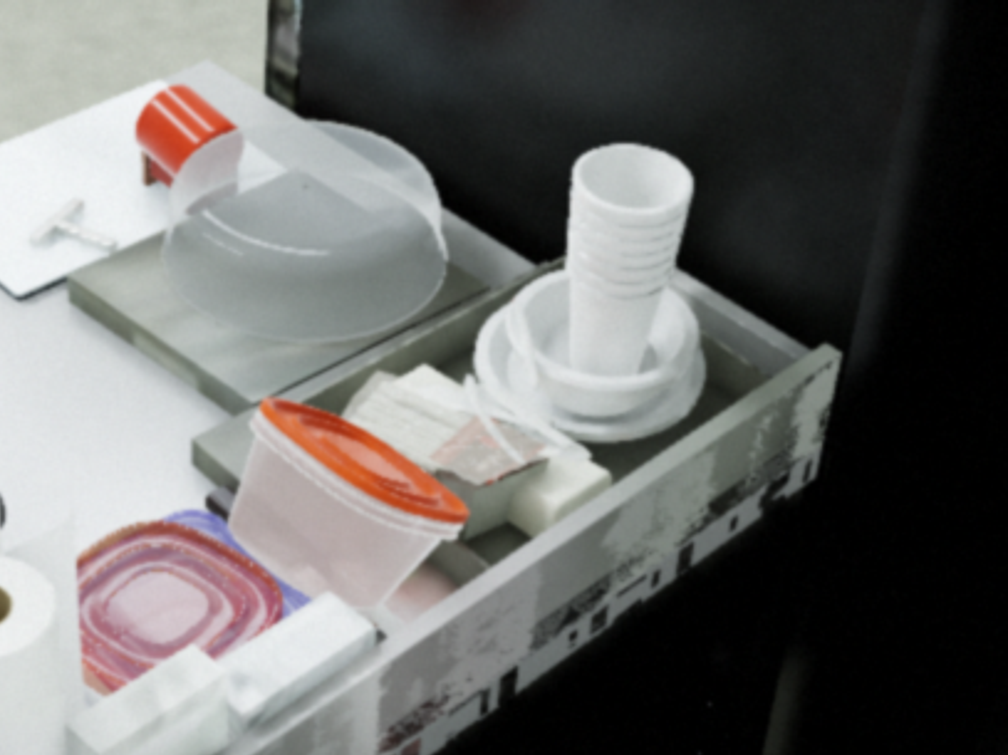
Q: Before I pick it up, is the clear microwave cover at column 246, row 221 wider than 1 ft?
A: No
